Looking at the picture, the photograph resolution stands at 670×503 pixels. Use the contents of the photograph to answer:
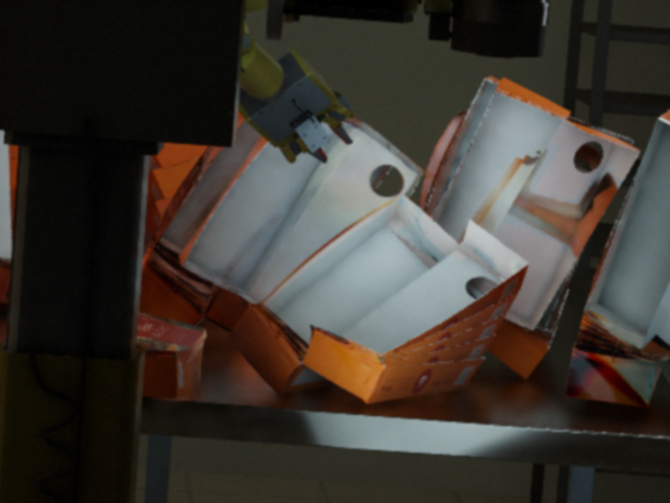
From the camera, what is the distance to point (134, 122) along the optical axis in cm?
303.5

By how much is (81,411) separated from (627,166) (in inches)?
35.03

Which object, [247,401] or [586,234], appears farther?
[586,234]

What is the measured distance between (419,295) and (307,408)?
23.9cm

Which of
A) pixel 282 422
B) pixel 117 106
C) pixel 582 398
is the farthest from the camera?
pixel 582 398

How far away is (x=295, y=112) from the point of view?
3539 millimetres

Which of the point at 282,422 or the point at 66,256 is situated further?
the point at 282,422

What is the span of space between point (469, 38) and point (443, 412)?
532 mm

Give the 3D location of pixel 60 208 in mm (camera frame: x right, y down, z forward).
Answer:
(-269, -42, 3064)

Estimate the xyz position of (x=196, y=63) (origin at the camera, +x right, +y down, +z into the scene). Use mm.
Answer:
(-135, -182, 3030)

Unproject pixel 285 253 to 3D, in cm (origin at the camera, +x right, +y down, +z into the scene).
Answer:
(-6.0, 0.3, 379.7)

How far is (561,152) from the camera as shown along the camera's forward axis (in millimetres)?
3669

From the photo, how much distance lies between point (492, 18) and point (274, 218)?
0.830 meters

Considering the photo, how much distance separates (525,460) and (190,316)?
58.2 cm

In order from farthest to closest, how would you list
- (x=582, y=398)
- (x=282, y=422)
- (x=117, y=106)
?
1. (x=582, y=398)
2. (x=282, y=422)
3. (x=117, y=106)

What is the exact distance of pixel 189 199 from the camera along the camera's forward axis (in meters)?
3.884

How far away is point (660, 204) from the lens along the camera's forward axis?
11.448 feet

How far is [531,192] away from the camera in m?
3.680

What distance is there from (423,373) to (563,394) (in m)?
0.230

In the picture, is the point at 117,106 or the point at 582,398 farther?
the point at 582,398

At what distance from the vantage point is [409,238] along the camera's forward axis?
3.669 metres

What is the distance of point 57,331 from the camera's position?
3.076m

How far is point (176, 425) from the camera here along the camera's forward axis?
338.7cm
